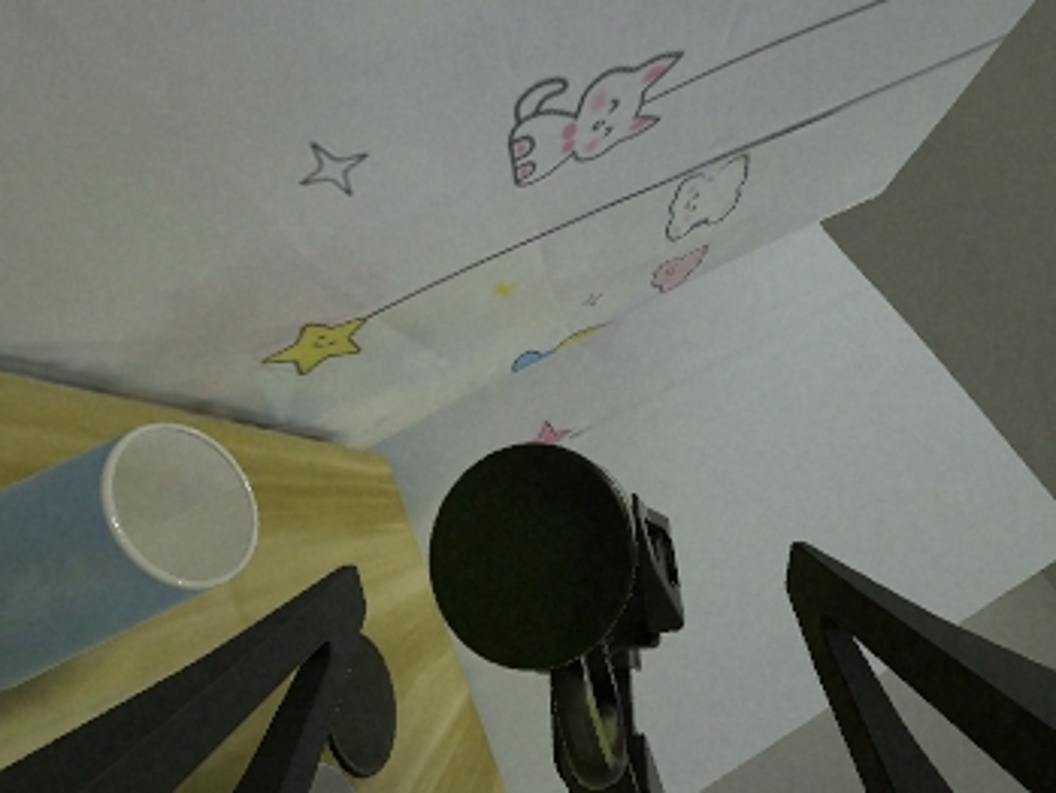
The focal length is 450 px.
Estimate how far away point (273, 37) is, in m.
0.19
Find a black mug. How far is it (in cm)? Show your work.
Pixel: (561, 546)
Edge pixels: (442, 615), (619, 615)
Span in pixels = 619 - 442 = 177 px
Actual span ~ 6.5 cm
Distance = focal length * actual span / span in pixels = 450 * 6.5 / 177 = 16.5 cm
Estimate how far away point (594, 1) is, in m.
0.24
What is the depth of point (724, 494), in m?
0.71
